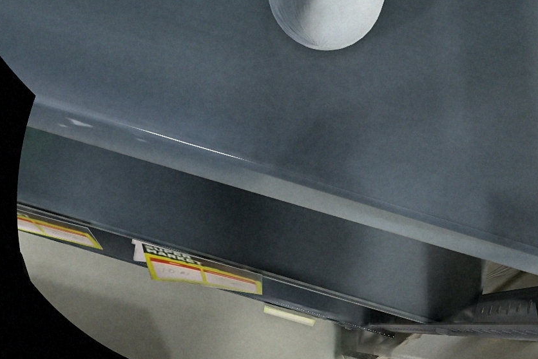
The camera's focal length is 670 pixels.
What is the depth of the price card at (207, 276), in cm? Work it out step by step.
Real size ≈ 10.4 cm
Endpoints: (146, 261), (262, 290)
Size in the image = √((262 − 146)² + (290 − 261)²) = 120 px
Depth = focal length × real size ÷ size in the image = 670 × 10.4 ÷ 120 = 58.1 cm
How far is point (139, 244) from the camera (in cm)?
83.5
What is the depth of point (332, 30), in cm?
16.4
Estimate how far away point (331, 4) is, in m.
0.16
